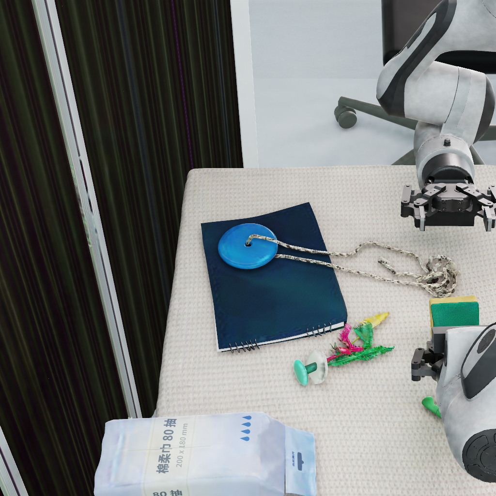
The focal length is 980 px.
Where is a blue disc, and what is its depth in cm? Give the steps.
Pixel: (232, 239)
Endpoints: (217, 246), (277, 246)
Span in the image = 277 - 217 = 60 px
Physical span ≈ 10.2 cm
Distance = focal length · physical span / span in the image = 980 · 10.2 / 60 = 166.6 cm
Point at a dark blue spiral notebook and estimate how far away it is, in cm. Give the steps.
Pixel: (251, 317)
Endpoints: (211, 290), (328, 266)
Span in the image = √((328 - 211)² + (290 - 266)²) = 119 px
Physical span ≈ 20.2 cm
Distance = focal length · physical span / span in the image = 980 · 20.2 / 119 = 166.4 cm
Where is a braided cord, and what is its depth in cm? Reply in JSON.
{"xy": [430, 284], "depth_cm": 161.4}
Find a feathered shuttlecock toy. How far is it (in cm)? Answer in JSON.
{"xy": [315, 357], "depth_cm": 150.1}
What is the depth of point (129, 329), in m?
2.12
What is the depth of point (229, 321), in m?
1.58
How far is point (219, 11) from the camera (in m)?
2.23
